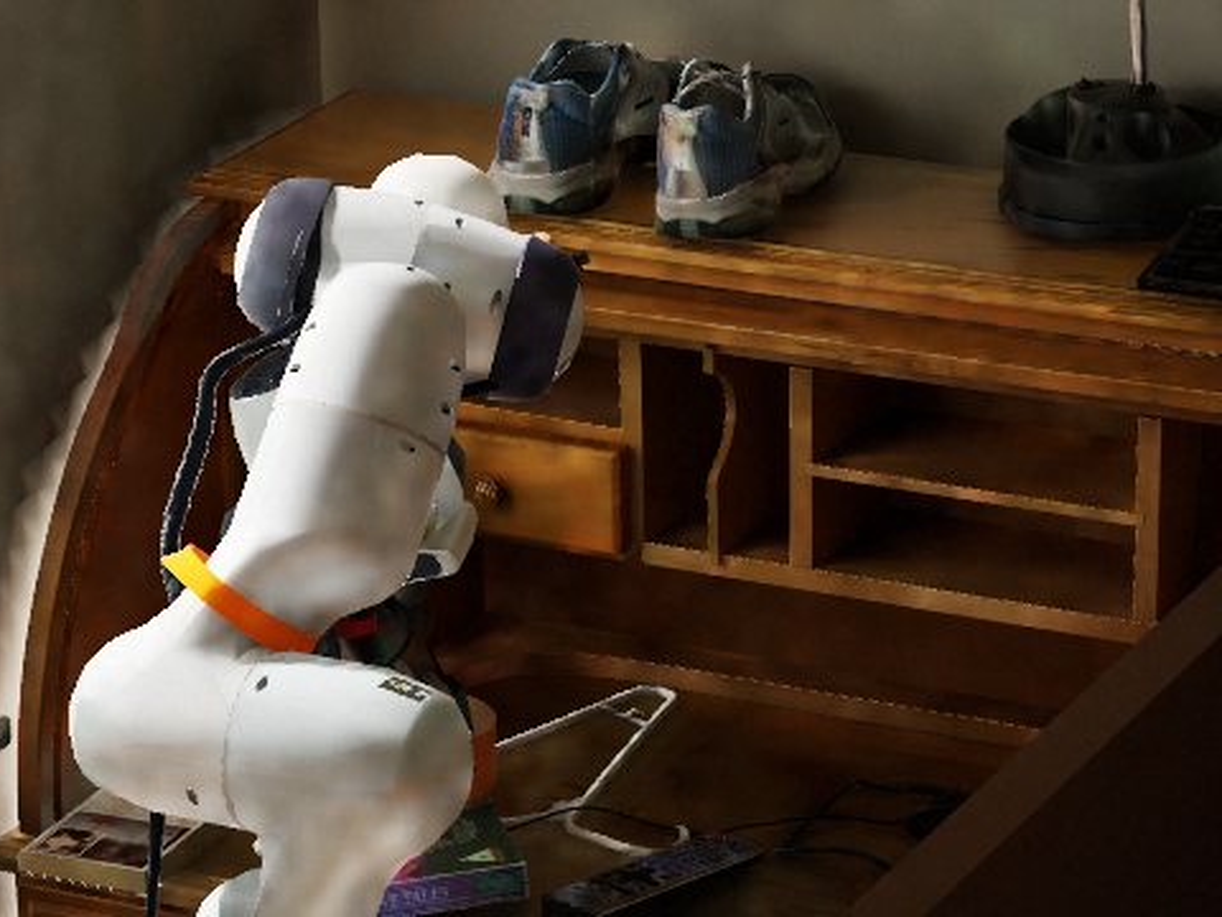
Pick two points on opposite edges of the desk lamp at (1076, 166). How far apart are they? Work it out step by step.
True size ≈ 14.5 cm
Edge pixels: (1003, 214), (1172, 104)
Apparent size = √((1172 - 1003)² + (214 - 104)²) = 202 px
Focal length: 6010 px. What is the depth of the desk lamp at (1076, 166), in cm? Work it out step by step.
Depth = focal length · true size / apparent size = 6010 · 14.5 / 202 = 431.4 cm
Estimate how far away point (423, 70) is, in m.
4.720
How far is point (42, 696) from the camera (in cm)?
438.5
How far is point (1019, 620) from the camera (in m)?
4.352
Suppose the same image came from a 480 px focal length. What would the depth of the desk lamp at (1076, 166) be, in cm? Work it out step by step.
Depth = focal length · true size / apparent size = 480 · 14.5 / 202 = 34.5 cm
